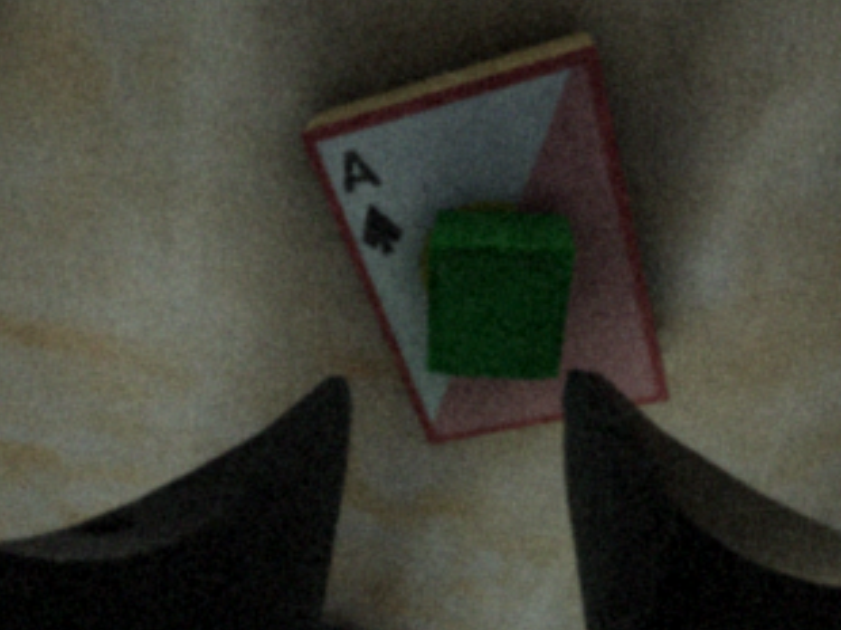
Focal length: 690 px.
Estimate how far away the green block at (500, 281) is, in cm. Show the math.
Real span ~ 3.6 cm
Endpoints: (496, 376), (503, 211)
Apparent span = sqrt((503 - 496)**2 + (376 - 211)**2) = 165 px
Distance = focal length * real span / apparent span = 690 * 3.6 / 165 = 15.1 cm
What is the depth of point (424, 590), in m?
0.253
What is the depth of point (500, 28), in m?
0.156
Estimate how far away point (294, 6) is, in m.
0.156
